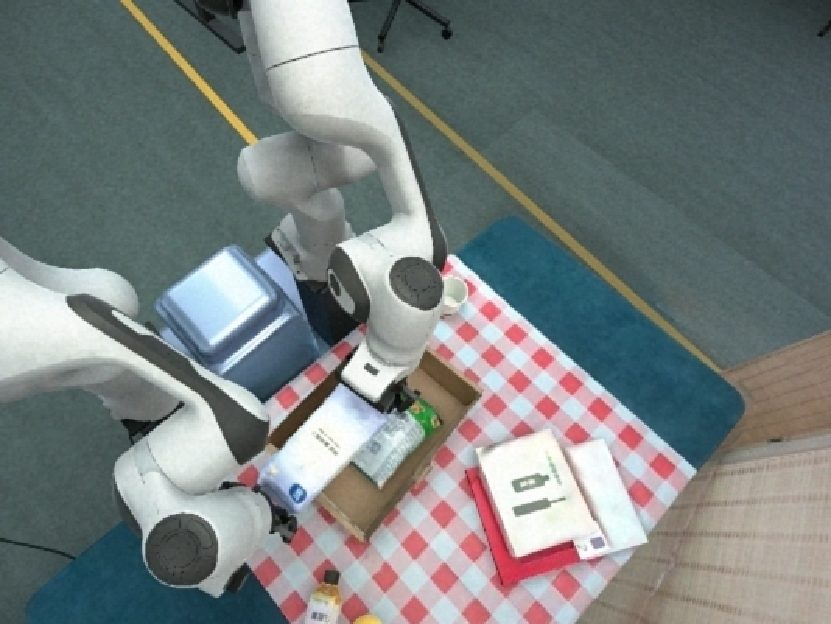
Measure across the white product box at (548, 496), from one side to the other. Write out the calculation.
Physical span ~ 17.0 cm
Opposite edges: (498, 515), (577, 486)
Span in pixels = sqrt((577 - 498)**2 + (515 - 486)**2) = 84 px
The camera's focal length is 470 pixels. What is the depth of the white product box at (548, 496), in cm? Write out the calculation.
Depth = focal length * physical span / span in pixels = 470 * 17.0 / 84 = 95.1 cm
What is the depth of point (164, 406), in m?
0.989
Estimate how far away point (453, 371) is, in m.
0.948
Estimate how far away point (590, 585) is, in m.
0.902
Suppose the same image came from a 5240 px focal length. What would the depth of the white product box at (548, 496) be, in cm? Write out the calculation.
Depth = focal length * physical span / span in pixels = 5240 * 17.0 / 84 = 1060.5 cm
